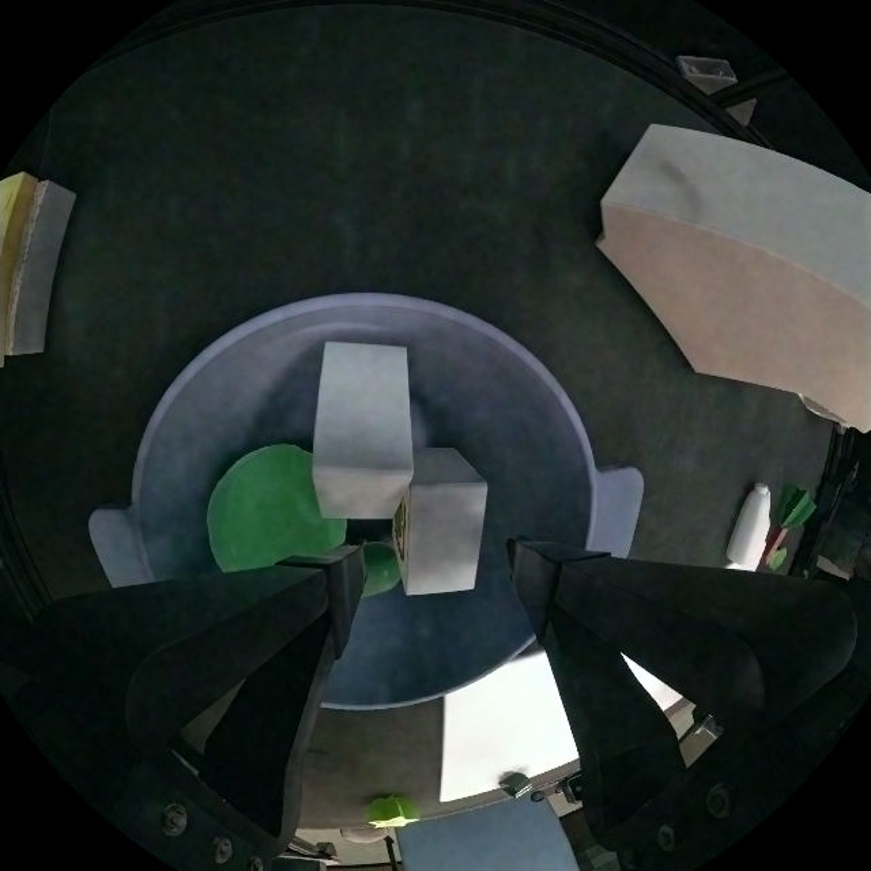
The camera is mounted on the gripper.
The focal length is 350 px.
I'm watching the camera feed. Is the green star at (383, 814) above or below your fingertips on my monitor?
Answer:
Below.
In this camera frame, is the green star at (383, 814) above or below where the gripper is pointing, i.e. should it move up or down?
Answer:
Down.
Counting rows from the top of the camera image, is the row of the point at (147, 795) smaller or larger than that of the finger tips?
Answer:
Larger.
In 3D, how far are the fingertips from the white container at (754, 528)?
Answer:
270 mm.
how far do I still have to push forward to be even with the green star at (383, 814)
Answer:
10 mm.
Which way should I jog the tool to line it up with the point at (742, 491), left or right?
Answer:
Right.
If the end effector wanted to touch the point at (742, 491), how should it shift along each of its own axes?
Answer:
Right: 247 mm, down: 40 mm and forward: 102 mm.
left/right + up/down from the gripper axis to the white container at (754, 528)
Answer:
Right: 250 mm and down: 63 mm.
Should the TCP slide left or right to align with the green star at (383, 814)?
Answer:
Left.
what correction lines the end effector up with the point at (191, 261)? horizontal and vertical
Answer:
Left: 86 mm and up: 90 mm.
